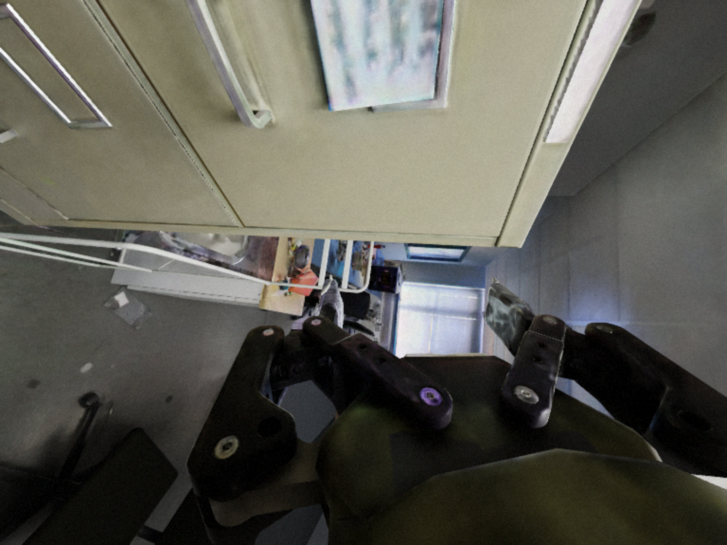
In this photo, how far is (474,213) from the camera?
0.863ft

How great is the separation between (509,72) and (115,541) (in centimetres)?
184.8

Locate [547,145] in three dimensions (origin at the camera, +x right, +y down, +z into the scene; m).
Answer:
(0.138, -0.096, 0.202)

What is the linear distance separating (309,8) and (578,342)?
0.764ft

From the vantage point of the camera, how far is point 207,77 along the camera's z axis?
21.0 cm

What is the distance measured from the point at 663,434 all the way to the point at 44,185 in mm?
613

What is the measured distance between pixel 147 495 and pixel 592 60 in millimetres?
1860

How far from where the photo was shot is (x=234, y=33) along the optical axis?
18.4 cm

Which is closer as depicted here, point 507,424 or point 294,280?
point 507,424

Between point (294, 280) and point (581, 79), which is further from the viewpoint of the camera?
point (294, 280)

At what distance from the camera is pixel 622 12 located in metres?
0.142

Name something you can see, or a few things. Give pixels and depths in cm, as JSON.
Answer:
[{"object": "chair", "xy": [110, 512], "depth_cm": 104.3}]

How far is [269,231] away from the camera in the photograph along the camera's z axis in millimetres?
347

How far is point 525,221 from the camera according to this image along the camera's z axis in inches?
10.25

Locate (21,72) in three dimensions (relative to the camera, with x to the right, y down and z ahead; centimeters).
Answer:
(-30.0, -17.6, 23.6)

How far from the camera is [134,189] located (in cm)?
33.6

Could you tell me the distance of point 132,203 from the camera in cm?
36.0

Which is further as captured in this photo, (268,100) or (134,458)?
(134,458)
